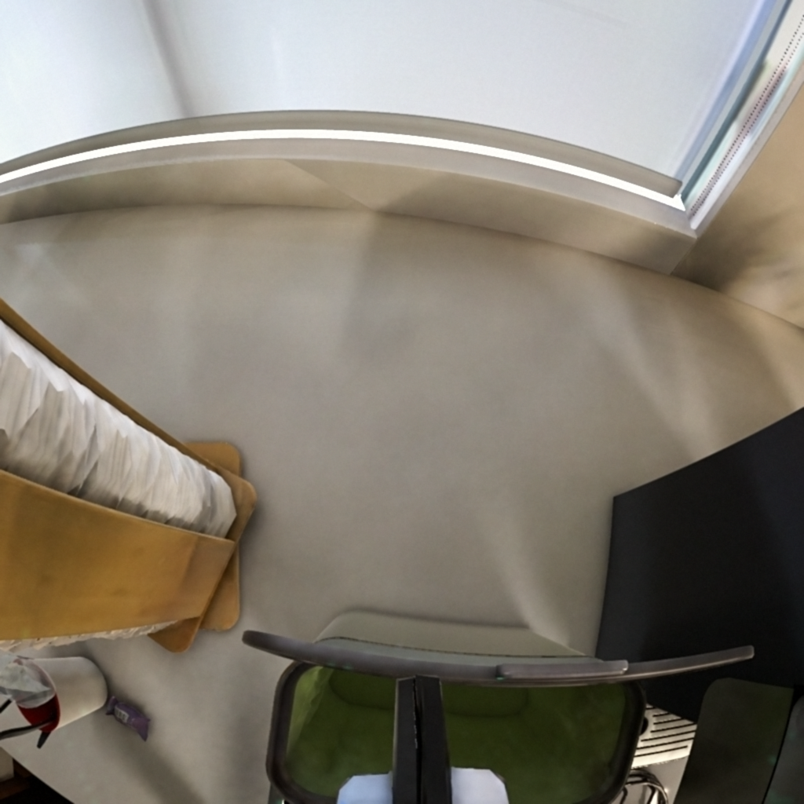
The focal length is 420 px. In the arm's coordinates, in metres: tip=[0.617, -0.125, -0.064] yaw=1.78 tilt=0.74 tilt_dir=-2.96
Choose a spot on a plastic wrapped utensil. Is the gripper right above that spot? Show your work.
Plastic wrapped utensil: at (16, 669)
Going straight down, the gripper lands at: (414, 671)
Error right in the image ~ -0.349 m
Error up in the image ~ -0.110 m
Image right, in the arm's axes = (cos(yaw), sin(yaw)) = (cos(1.78), sin(1.78)) = (-0.208, 0.978)
Image up, in the arm's axes = (-sin(yaw), cos(yaw)) = (-0.978, -0.208)
Move = error right * image right + error up * image up = -0.349 * (-0.208, 0.978) + (-0.110) * (-0.978, -0.208) = (0.180, -0.318) m
Target = tip + move = (0.617, -0.125) + (0.180, -0.318) = (0.797, -0.443) m
Distance to move = sqrt(0.180**2 + (-0.318)**2) = 0.365 m
Lined up (within 0.02 m)? 0.365 >= 0.02, so no
